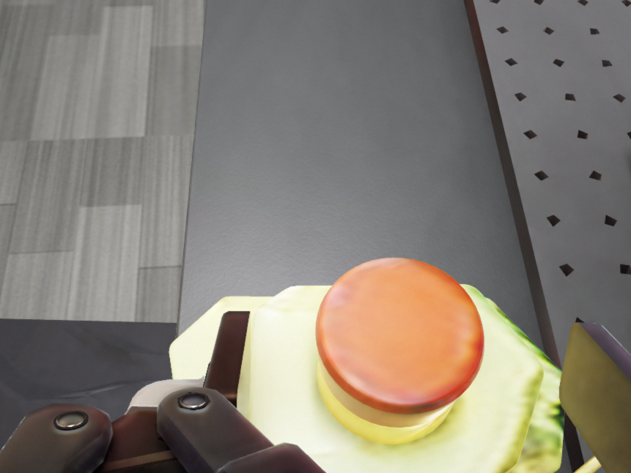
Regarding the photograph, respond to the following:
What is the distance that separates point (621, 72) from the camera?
1.184 ft

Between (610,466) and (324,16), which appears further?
(324,16)

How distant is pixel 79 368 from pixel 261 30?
0.986m

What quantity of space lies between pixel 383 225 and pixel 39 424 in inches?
8.79

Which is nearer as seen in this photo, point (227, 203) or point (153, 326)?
point (227, 203)

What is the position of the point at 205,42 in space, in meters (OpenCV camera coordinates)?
(-0.060, -0.106, 0.379)

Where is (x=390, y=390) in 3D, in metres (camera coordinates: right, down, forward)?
(0.017, 0.035, 0.156)

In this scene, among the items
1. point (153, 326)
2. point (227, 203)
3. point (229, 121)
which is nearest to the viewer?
point (227, 203)

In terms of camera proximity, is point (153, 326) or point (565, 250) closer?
point (565, 250)

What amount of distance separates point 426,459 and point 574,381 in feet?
0.141

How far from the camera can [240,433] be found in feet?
0.349

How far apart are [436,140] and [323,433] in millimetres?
202

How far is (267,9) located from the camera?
398 millimetres

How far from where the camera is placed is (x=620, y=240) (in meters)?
0.300

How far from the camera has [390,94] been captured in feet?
1.189

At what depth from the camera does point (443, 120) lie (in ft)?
1.160

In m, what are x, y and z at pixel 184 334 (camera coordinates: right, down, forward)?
(-0.040, 0.030, 0.212)

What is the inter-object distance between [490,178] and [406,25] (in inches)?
4.54

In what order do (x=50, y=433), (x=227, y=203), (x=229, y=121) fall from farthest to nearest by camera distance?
(x=229, y=121), (x=227, y=203), (x=50, y=433)

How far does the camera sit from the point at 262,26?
1.276ft

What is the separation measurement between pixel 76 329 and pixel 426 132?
41.86 inches

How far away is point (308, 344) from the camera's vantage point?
194mm

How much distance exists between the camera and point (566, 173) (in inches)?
12.60
